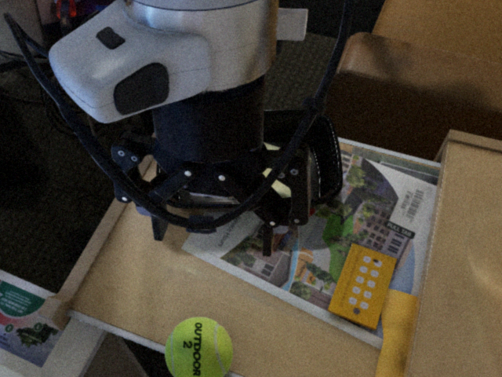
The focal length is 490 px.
1. How much is the width of the yellow rectangular box, in meters?
0.051
2. what depth is the green ball at
(in meters)
0.448
3. Estimate the distance from the camera to the yellow rectangular box. (in meters)
0.522
